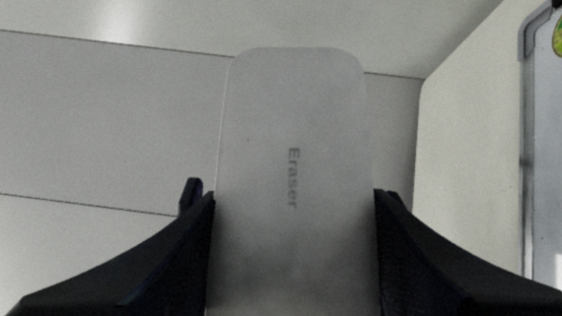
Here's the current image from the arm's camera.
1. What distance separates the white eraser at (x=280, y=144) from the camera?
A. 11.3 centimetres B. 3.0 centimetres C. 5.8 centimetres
A
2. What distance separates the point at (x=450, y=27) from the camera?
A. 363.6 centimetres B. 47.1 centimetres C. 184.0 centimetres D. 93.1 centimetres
B
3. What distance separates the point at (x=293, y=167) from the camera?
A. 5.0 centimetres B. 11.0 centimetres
B
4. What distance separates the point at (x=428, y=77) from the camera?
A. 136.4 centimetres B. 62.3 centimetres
B
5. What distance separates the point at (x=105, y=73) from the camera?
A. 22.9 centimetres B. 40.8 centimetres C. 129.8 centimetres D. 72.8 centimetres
D
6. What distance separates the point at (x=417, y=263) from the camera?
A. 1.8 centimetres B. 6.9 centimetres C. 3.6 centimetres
B
